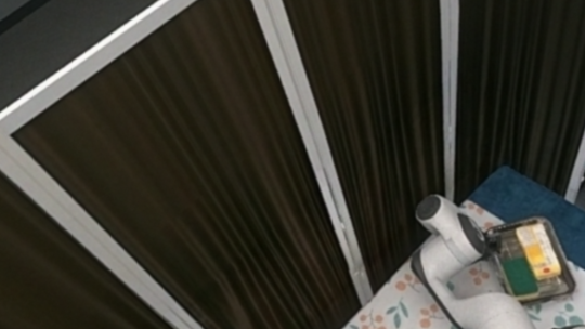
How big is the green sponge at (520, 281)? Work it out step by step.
True size ≈ 11.0 cm
Opposite edges: (512, 259), (527, 298)
Apparent size = sqrt((527 - 512)^2 + (298 - 259)^2) = 42 px
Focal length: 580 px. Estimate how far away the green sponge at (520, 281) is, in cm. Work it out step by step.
Distance = focal length * true size / apparent size = 580 * 11.0 / 42 = 151.9 cm
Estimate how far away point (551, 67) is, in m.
1.691
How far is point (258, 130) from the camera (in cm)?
121.0
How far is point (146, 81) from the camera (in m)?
0.964
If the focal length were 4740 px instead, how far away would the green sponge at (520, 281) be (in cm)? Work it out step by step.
Distance = focal length * true size / apparent size = 4740 * 11.0 / 42 = 1241.4 cm
